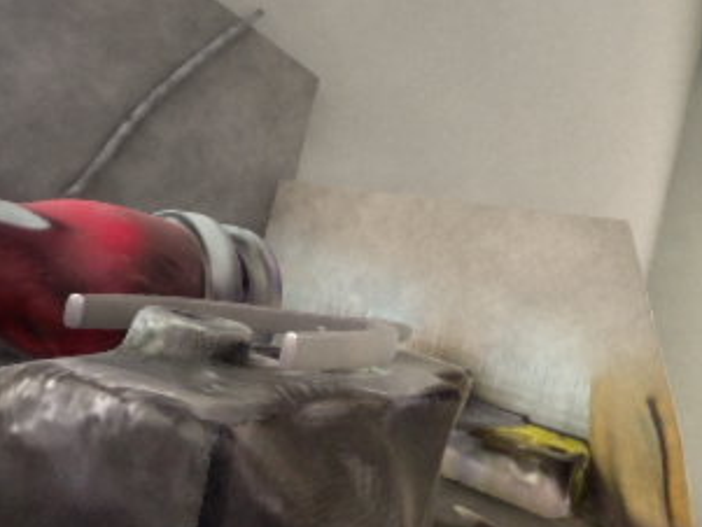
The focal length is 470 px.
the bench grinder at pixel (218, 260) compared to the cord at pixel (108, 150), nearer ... bench grinder
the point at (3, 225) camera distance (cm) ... 13.2
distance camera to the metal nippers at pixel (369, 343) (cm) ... 8.7
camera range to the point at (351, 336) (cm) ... 8.3
